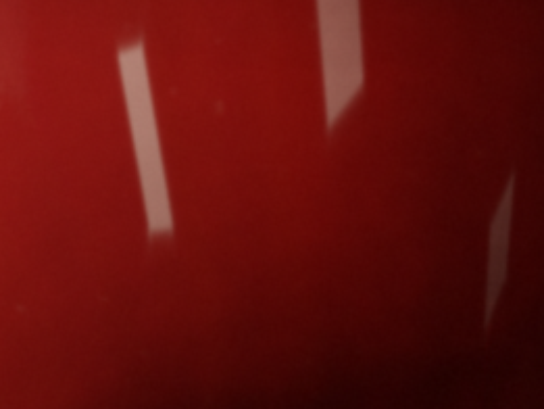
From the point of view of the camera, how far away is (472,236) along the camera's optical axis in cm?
7.3

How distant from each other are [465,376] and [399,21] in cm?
2.2

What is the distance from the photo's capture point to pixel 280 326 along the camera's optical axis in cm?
7.4

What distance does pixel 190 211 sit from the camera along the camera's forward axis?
7.1cm

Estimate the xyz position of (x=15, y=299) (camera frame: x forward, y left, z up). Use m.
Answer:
(0.077, 0.014, -0.005)

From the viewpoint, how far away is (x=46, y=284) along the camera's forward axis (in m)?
0.075

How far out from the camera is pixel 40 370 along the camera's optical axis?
79mm

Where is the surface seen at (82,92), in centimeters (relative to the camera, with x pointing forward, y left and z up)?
(6.8, 0.9, 0.5)

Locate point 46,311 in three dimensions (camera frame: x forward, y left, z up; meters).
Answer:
(0.076, 0.012, -0.006)

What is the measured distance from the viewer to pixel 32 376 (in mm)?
79

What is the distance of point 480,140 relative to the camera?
70 millimetres

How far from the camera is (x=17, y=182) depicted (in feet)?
0.237

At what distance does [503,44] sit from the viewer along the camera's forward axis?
6.8 centimetres
